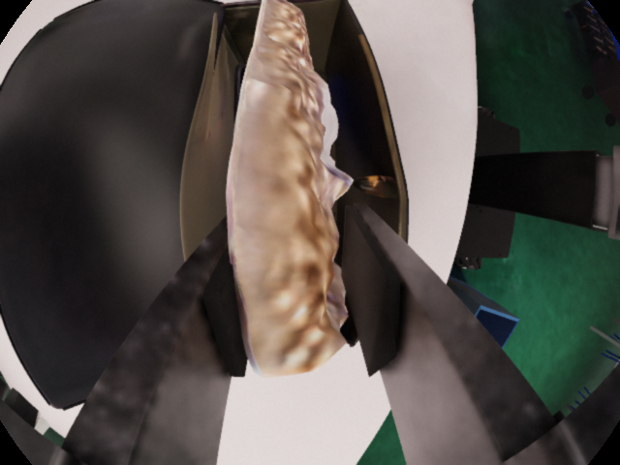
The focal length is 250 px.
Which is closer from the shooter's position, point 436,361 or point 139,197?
point 436,361

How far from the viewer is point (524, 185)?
0.40 m

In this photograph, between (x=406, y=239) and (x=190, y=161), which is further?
(x=406, y=239)

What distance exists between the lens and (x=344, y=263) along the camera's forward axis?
0.07 m

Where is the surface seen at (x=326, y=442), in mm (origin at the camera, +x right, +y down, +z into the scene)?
(31, 387, 346)

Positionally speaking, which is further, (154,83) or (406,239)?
(406,239)

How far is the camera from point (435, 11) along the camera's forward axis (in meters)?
0.21

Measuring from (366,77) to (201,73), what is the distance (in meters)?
0.10

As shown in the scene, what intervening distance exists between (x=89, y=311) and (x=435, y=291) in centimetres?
15.7

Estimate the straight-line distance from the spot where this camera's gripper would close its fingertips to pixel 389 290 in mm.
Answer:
43

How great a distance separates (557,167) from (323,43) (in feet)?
1.58

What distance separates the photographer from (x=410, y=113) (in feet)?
0.80

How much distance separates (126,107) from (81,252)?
81 mm

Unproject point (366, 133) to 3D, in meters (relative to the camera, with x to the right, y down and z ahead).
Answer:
(0.039, -0.068, 0.160)

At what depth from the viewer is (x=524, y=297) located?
118.6 centimetres

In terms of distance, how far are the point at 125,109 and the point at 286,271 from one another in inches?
4.84

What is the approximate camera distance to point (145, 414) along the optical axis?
15mm

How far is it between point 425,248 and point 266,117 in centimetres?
27.3

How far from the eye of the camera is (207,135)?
11.4 cm

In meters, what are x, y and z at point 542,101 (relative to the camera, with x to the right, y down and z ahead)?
(1.476, -0.835, 0.934)

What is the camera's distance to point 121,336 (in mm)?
106

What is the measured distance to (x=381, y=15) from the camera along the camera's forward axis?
217mm

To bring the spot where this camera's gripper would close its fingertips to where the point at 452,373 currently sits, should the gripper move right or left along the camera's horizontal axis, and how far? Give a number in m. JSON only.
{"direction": "right", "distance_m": 0.018}

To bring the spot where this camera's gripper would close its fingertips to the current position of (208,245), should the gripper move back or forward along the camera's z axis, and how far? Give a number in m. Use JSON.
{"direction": "back", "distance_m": 0.030}

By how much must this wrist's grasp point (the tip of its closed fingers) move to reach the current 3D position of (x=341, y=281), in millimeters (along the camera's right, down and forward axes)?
(14, 14, 7)
